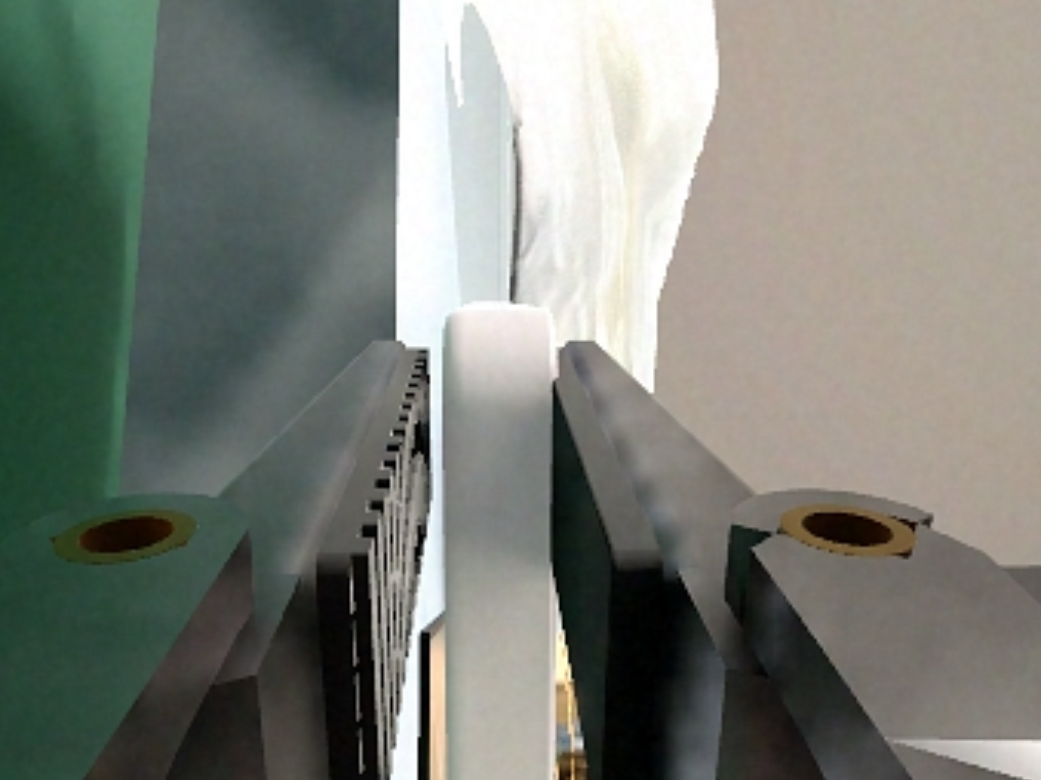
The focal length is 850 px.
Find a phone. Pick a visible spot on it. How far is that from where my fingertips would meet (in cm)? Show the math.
Where the fingertips would meet: at (485, 426), depth ≈ 11.0 cm
Phone: at (520, 621), depth ≈ 9.5 cm
Forward = object depth - fingertip depth = 9.5 - 11.0 = -1.5 cm
Right of the fingertips ≈ 0.4 cm
Down from the fingertips ≈ 2.2 cm
Total distance = √(forward² + right² + down²) = √((-1.5)² + 0.4² + 2.2²) = 2.7 cm
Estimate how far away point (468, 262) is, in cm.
32.4
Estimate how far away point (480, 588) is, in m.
0.095
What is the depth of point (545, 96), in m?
0.179
